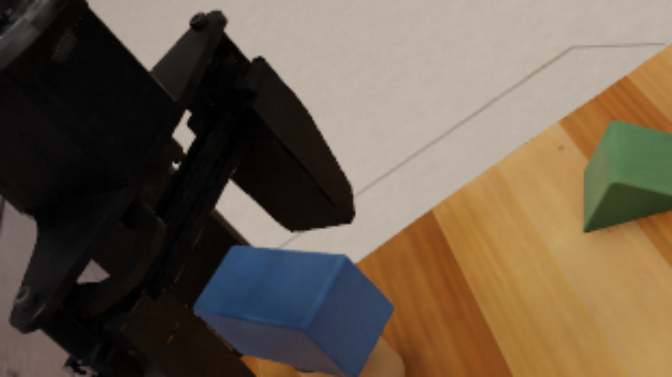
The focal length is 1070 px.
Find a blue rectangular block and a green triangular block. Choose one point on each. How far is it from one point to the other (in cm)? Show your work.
Blue rectangular block: at (319, 298), depth ≈ 32.6 cm
Green triangular block: at (621, 188), depth ≈ 34.2 cm
Gap in the image plane ≈ 10.2 cm
Depth gap = 34.2 - 32.6 = 1.6 cm
Distance = √(gap in the image plane² + depth gap²) = √(10.2² + 1.6²) = 10.3 cm
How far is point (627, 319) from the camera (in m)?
0.325
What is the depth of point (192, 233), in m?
0.262
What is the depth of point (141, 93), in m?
0.251
